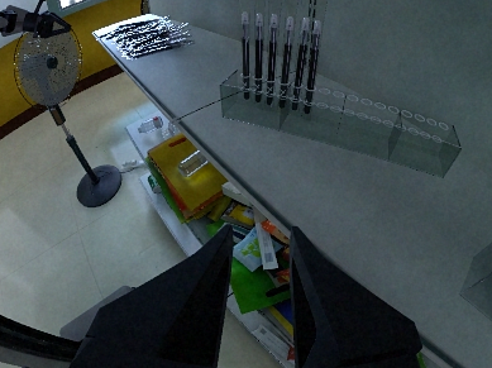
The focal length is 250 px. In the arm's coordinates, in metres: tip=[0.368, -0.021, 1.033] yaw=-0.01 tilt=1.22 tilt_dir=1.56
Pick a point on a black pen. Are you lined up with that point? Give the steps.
Black pen: pixel (262, 5)
Going straight down, the gripper lands at: (260, 341)
Gap right in the picture ≈ -0.006 m
Gap up in the picture ≈ 0.241 m
Picture right, in the arm's axes = (cos(yaw), sin(yaw)) = (cos(-0.01), sin(-0.01)) = (1.000, -0.010)
Picture up, in the arm's axes = (-sin(yaw), cos(yaw)) = (0.010, 1.000)
Move = gap right · picture right + gap up · picture up = -0.006 · (1.000, -0.010) + 0.241 · (0.010, 1.000) = (-0.004, 0.241) m
New position = tip + move = (0.368, -0.021) + (-0.004, 0.241) = (0.364, 0.220) m
Length of the move = √((-0.004)² + 0.241²) = 0.241 m
Lined up (within 0.02 m)? 0.241 ≥ 0.02, so no
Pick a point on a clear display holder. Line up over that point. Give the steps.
Clear display holder: pixel (343, 114)
Going straight down, the gripper lands at: (260, 341)
Gap right in the picture ≈ 0.085 m
Gap up in the picture ≈ 0.168 m
Picture right, in the arm's axes = (cos(yaw), sin(yaw)) = (cos(-0.01), sin(-0.01)) = (1.000, -0.010)
Picture up, in the arm's axes = (-sin(yaw), cos(yaw)) = (0.010, 1.000)
Move = gap right · picture right + gap up · picture up = 0.085 · (1.000, -0.010) + 0.168 · (0.010, 1.000) = (0.087, 0.167) m
New position = tip + move = (0.368, -0.021) + (0.087, 0.167) = (0.455, 0.146) m
Length of the move = √(0.087² + 0.167²) = 0.188 m
Lined up to begin with (within 0.02 m)? 0.188 ≥ 0.02, so no
